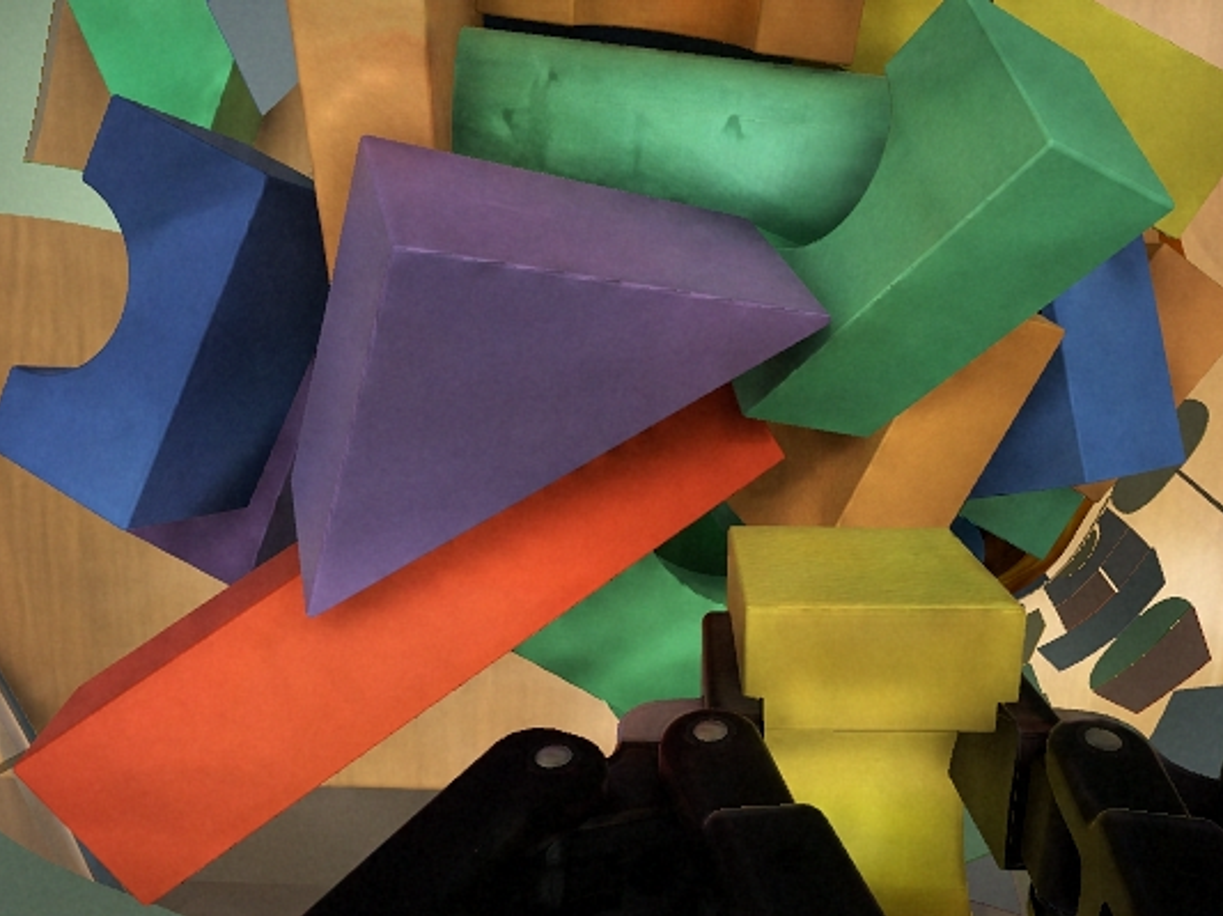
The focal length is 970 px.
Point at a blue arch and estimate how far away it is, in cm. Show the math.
Position in the image: (205, 267)
Opposite edges: (102, 518), (243, 142)
Size in the image = √((243 - 102)² + (518 - 142)²) = 402 px
Real size ≈ 7.7 cm
Depth = focal length × real size / size in the image = 970 × 7.7 / 402 = 18.6 cm
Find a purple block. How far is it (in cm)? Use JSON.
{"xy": [469, 285], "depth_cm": 13.8}
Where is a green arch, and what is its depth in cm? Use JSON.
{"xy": [925, 278], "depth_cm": 16.1}
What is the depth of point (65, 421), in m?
0.19
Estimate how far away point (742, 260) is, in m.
0.17
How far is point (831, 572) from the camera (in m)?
0.14
